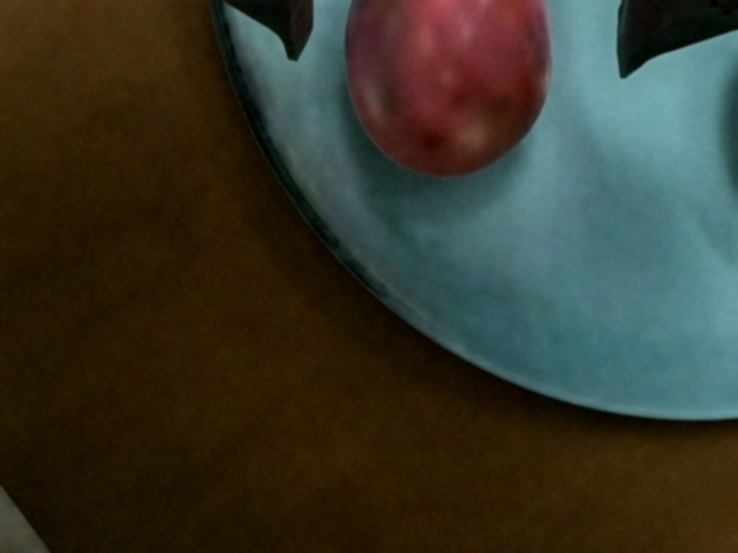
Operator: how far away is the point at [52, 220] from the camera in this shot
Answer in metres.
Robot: 0.205 metres
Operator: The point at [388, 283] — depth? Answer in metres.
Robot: 0.192 metres
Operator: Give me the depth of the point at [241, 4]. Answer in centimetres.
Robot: 13.5 centimetres
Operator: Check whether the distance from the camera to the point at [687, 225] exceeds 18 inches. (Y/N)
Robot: N
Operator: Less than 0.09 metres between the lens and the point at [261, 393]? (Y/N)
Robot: N
